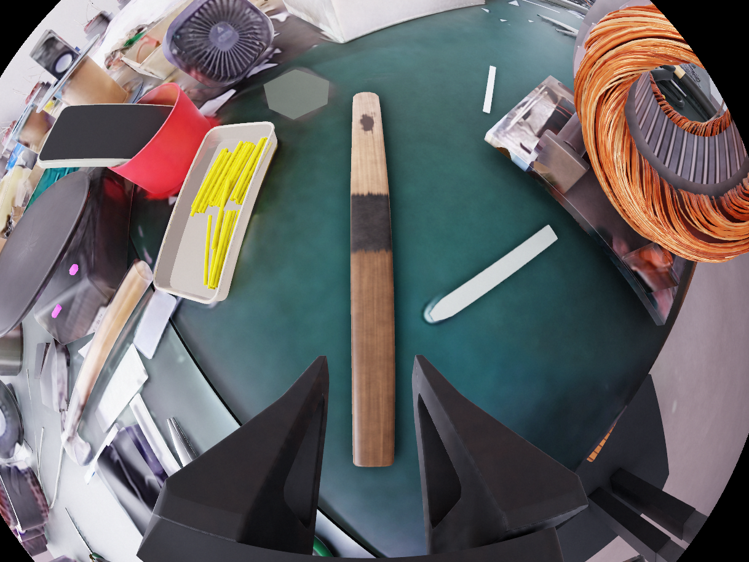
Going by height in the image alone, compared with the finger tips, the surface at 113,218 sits higher.
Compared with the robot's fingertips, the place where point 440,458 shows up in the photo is lower.
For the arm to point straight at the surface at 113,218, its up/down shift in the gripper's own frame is 0.040 meters up.
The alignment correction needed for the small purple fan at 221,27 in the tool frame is 0.153 meters left and 0.227 meters up.
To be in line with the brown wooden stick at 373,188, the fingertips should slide 0.003 meters right.
